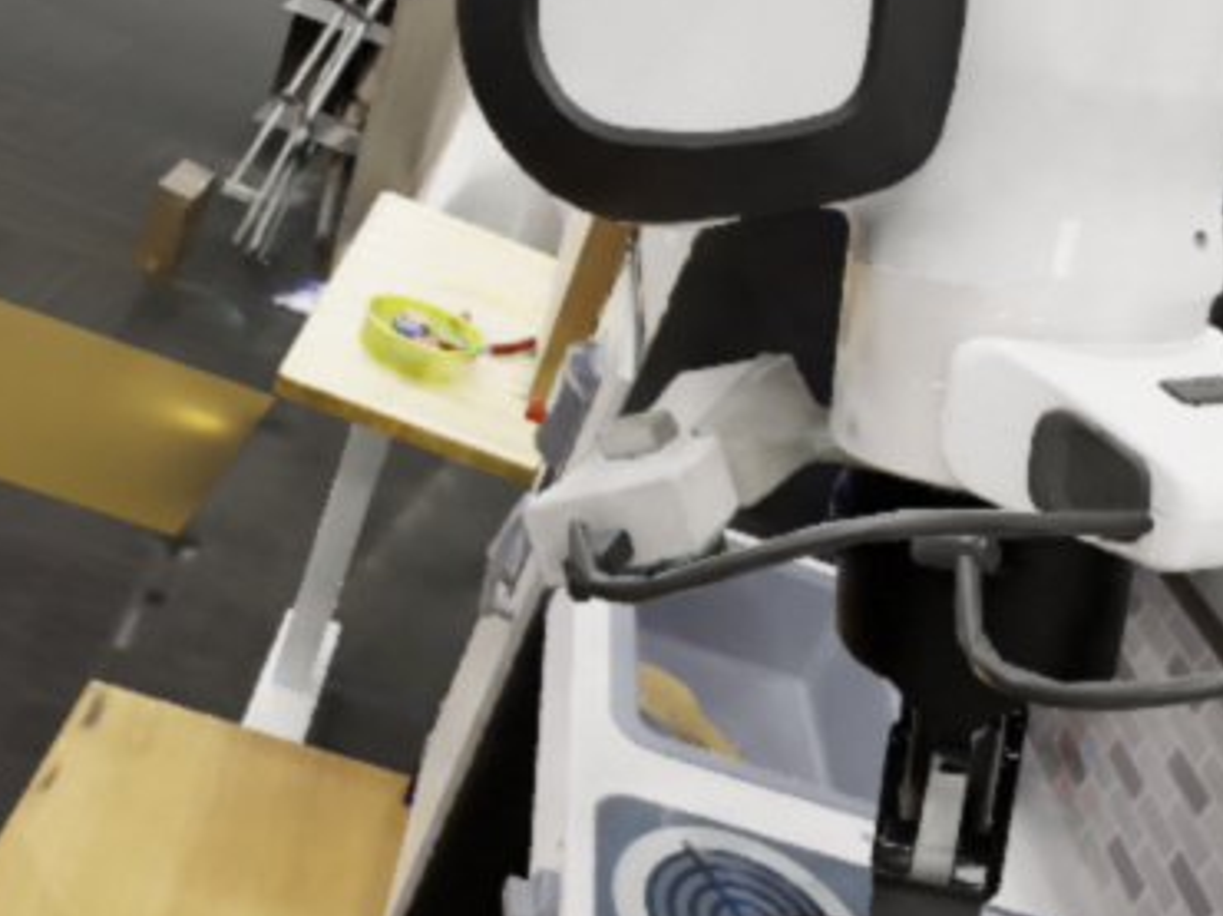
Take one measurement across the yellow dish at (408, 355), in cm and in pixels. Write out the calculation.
Real size ≈ 10.9 cm
Opposite edges: (364, 322), (475, 359)
Size in pixels = sqrt((475 - 364)^2 + (359 - 322)^2) = 117 px
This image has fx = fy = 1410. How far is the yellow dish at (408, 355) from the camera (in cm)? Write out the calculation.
Depth = focal length * real size / size in pixels = 1410 * 10.9 / 117 = 131.4 cm
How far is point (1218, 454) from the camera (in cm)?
27.9
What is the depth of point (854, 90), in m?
0.28
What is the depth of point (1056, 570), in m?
0.33
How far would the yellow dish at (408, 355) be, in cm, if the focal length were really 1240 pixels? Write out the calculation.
Depth = focal length * real size / size in pixels = 1240 * 10.9 / 117 = 115.5 cm
